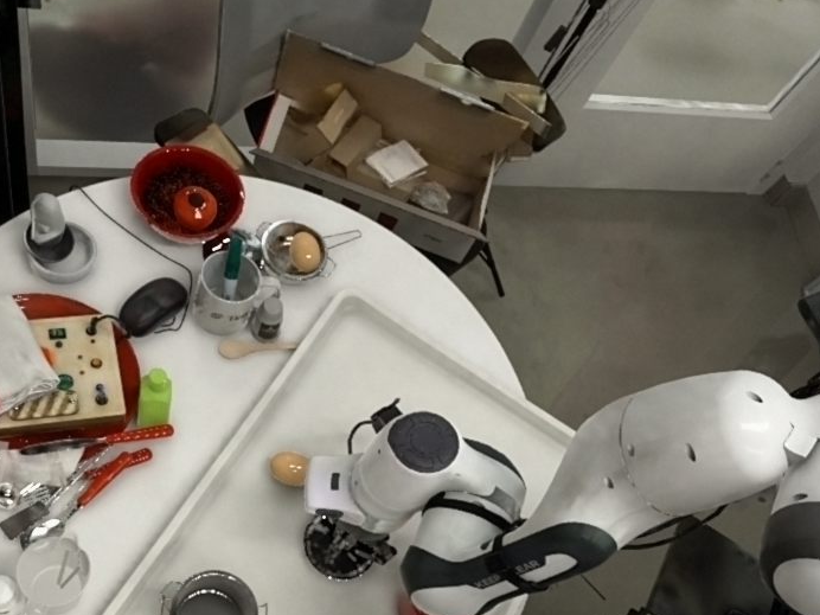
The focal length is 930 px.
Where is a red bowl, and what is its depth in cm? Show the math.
Position in the image: (203, 165)
Opposite edges: (148, 152), (226, 230)
Apparent span = sqrt((226 - 148)^2 + (230 - 152)^2) = 110 px
Physical span ≈ 16.5 cm
Depth = focal length * physical span / apparent span = 930 * 16.5 / 110 = 139.5 cm
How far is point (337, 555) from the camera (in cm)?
123.0
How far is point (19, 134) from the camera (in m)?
1.67
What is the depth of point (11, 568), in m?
1.13
